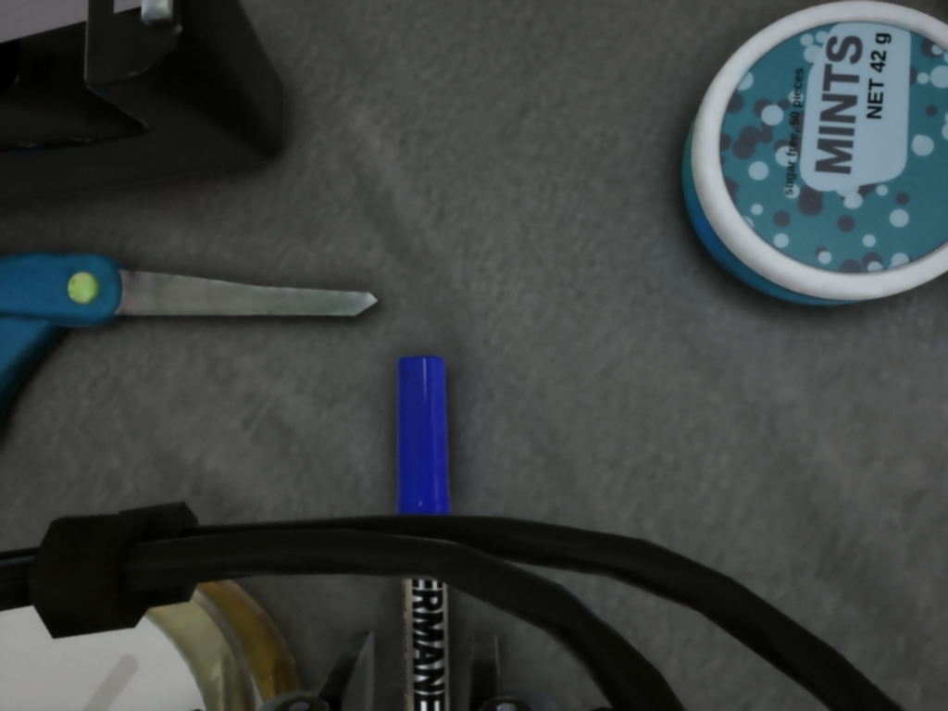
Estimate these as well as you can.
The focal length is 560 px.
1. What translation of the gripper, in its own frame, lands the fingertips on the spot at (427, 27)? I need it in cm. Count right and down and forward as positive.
-0.1, -19.4, +1.1
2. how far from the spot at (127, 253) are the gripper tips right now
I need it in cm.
16.1
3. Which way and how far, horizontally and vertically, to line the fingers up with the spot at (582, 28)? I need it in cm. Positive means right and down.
+4.8, -19.0
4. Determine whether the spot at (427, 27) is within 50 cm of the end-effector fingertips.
Yes
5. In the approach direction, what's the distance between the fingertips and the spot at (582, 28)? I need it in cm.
0.6
